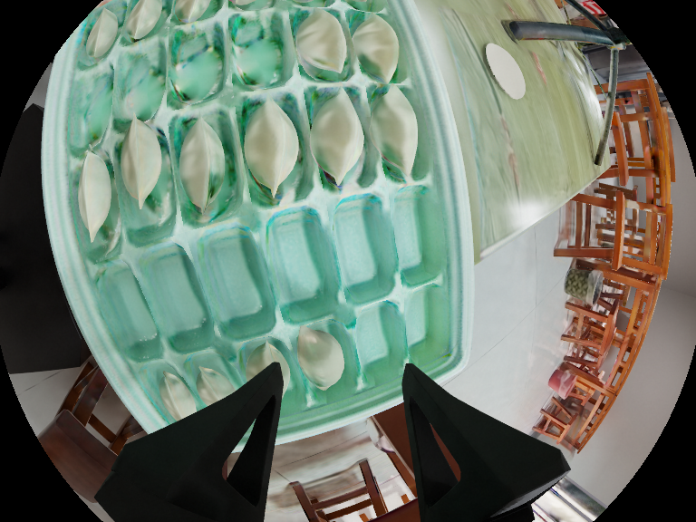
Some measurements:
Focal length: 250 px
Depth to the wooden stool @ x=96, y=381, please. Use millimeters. Close to 276 millimeters.
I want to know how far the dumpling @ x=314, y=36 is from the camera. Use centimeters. About 9.1 centimeters.
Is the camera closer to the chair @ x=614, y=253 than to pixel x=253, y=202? No.
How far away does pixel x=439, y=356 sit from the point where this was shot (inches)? Pixel x=439, y=356 sits about 6.5 inches away.
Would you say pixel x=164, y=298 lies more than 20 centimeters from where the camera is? No.
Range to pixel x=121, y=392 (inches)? About 3.4 inches from the camera.
